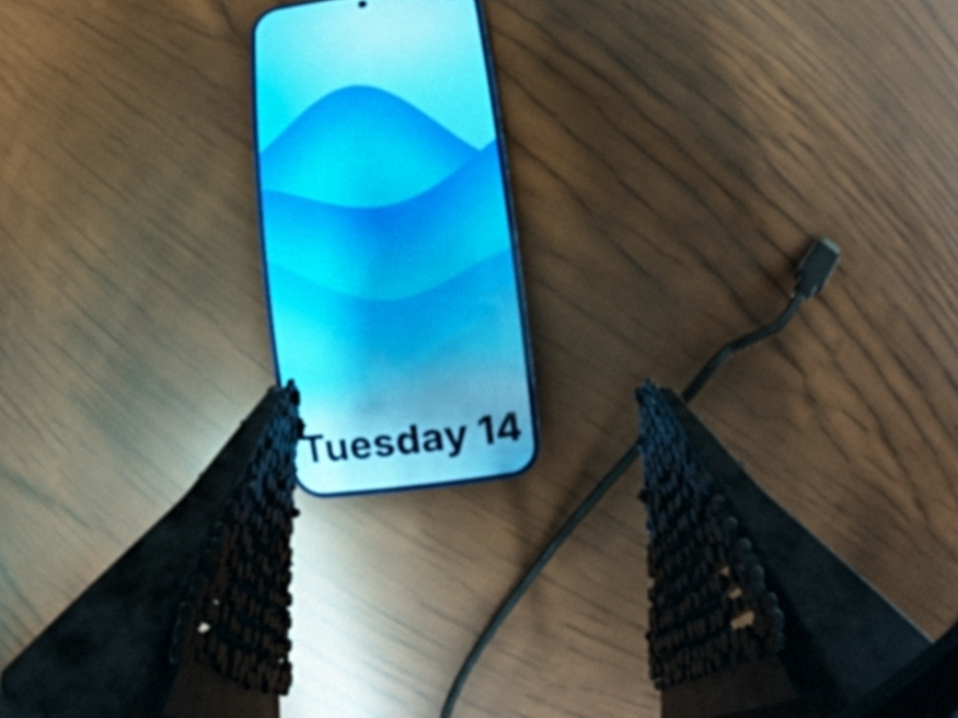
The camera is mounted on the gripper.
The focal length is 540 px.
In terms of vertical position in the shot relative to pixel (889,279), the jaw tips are further down.
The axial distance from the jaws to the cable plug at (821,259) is 6cm.
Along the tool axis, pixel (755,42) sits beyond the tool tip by 13cm.
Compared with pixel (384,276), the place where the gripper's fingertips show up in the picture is lower.
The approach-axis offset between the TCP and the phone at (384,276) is 5cm.
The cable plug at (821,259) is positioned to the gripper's right.
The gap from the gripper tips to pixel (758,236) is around 12cm.
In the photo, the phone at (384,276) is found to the left of the gripper.
